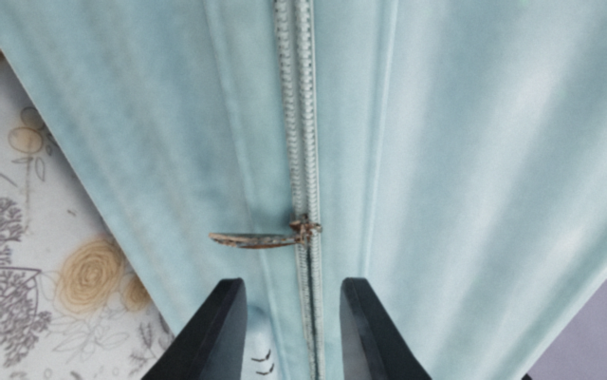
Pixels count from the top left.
Operator: how far till the fingertips are even with point (329, 11)
Reply in plain English.
Robot: Approximately 1.0 centimetres.
Operator: how far till the fingertips are even with point (294, 272)
Reply in plain English.
Robot: Approximately 4.5 centimetres.
Operator: how far till the fingertips are even with point (10, 230)
Reply in plain English.
Robot: Approximately 4.9 centimetres.
